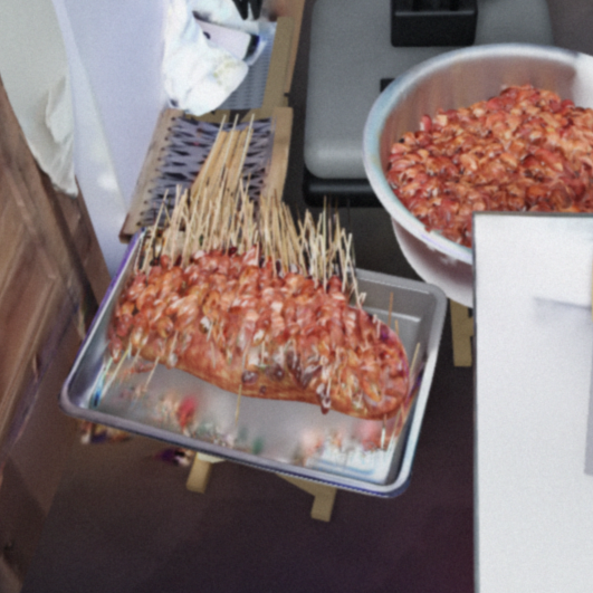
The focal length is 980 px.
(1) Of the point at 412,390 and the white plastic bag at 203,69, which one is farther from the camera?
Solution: white plastic bag at 203,69
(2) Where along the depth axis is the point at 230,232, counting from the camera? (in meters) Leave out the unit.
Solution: 1.5
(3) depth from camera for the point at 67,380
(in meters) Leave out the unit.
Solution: 1.4
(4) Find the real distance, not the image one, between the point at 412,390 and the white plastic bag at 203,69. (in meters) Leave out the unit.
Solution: 0.7
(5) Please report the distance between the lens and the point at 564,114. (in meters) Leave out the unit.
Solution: 1.5
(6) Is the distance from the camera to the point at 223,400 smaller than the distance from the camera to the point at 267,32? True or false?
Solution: True.
